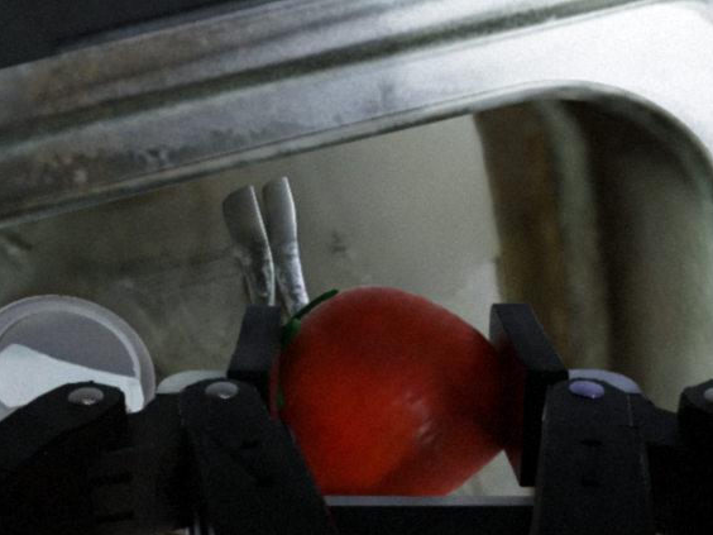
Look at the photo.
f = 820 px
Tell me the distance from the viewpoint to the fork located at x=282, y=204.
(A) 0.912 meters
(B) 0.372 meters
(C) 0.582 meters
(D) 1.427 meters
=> (B)
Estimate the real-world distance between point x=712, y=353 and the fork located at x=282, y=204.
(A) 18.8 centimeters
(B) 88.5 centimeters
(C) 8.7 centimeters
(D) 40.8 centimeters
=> (A)
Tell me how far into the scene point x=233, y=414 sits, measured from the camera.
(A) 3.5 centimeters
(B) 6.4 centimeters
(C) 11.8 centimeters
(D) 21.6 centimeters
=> (C)
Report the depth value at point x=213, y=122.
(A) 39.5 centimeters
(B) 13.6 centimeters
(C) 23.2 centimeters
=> (C)
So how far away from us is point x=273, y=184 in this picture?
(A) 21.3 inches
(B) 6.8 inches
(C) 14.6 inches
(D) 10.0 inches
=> (C)
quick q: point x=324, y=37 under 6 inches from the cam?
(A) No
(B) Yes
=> (A)
